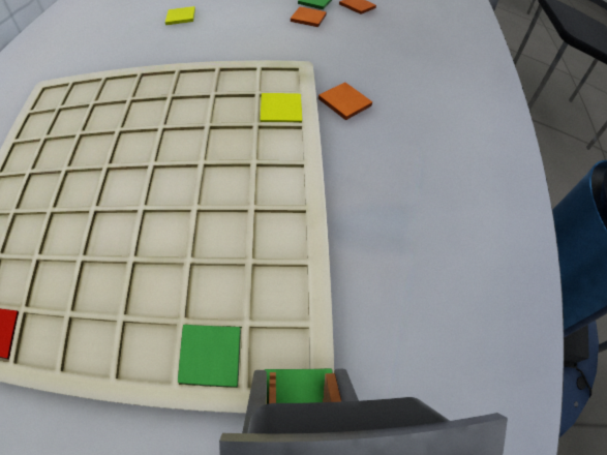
how far away is the red square tile located at (x=1, y=338) from the yellow square tile located at (x=275, y=101)
Answer in inches.
Answer:
Looks like 7.9 in.
How far away from the viewer does the red square tile located at (x=1, y=338) sit in inches?
Answer:
5.4 in or so.
From this vantage point, how far off is the orange square tile located at (x=339, y=99) in inches?
Answer:
Depth: 9.1 in.
Could you work out the distance between the cream grid board located at (x=99, y=260) and the orange square tile located at (x=339, y=99) in inches?
Answer:
My estimate is 6.6 in.
Under 20 in from the camera, the yellow square tile located at (x=275, y=101)?
Answer:
yep
Depth ordering question: the green square tile located at (x=211, y=359) in front of pixel (x=255, y=273) relative to the camera?
Answer:
yep
Find the depth of pixel (x=264, y=290). Answer in inches.
Answer:
6.5 in from the camera.
Depth of the cream grid board located at (x=99, y=260) from the viewer in inches?
Answer:
Roughly 6.5 in from the viewpoint.
